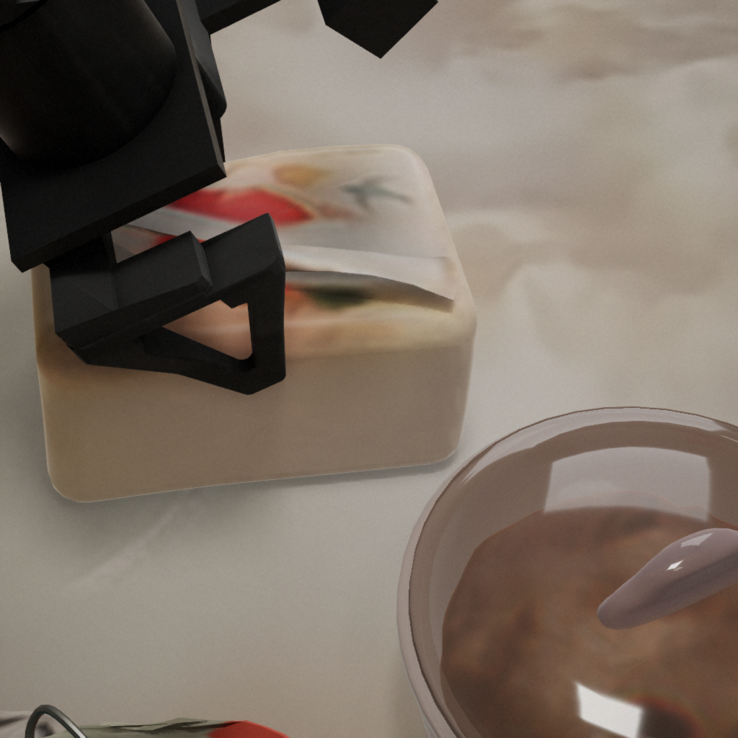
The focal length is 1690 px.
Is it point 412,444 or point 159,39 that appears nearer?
point 159,39

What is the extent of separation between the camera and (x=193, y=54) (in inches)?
19.58

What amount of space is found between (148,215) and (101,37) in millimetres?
112

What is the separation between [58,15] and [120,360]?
0.104m

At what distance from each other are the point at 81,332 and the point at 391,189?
0.147 m

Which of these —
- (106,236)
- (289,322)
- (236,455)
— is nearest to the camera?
(106,236)

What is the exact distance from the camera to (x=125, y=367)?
0.502 meters

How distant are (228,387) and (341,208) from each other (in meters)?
0.077

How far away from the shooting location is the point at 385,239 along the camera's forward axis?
0.565 metres

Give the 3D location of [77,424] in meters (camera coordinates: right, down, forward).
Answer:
(-0.094, 0.018, 0.543)

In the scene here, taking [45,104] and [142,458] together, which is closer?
[45,104]

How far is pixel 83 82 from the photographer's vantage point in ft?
1.512

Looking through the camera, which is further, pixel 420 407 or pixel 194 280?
pixel 420 407

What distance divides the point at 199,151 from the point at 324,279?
0.306 ft

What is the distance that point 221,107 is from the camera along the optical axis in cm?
51.2

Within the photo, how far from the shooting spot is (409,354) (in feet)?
1.803

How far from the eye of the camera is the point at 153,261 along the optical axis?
484 millimetres

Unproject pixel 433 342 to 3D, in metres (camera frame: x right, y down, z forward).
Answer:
(0.021, -0.009, 0.548)

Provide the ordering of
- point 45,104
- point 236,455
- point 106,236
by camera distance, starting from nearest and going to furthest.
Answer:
point 45,104 → point 106,236 → point 236,455

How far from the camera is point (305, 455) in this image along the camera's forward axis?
1.900 ft

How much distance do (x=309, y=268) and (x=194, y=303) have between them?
0.221 ft

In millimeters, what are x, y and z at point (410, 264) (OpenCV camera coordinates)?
(13, -34, 543)

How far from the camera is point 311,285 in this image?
54.7cm
